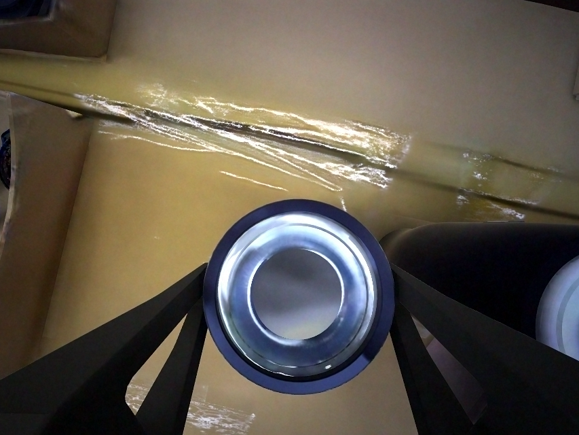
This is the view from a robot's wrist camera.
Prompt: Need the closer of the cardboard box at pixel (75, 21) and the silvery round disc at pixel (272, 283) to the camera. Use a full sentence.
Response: In the comparison between the cardboard box at pixel (75, 21) and the silvery round disc at pixel (272, 283), the closer to the camera is the silvery round disc.

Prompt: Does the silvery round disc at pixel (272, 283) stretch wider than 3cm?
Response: Yes

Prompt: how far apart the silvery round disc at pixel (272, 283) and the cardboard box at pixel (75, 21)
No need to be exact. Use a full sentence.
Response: From the silvery round disc at pixel (272, 283) to the cardboard box at pixel (75, 21) it is 30cm.

